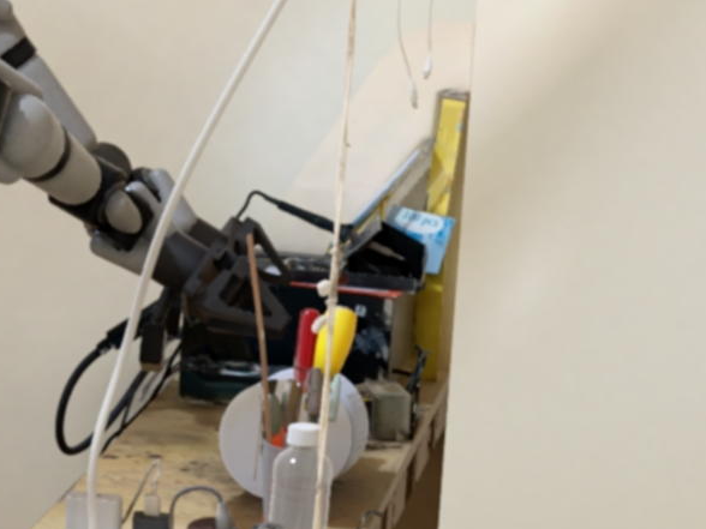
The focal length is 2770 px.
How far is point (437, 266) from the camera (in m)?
3.416
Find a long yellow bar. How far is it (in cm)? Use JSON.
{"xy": [455, 107], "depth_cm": 340.5}
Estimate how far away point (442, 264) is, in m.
3.428
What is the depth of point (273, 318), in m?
2.762
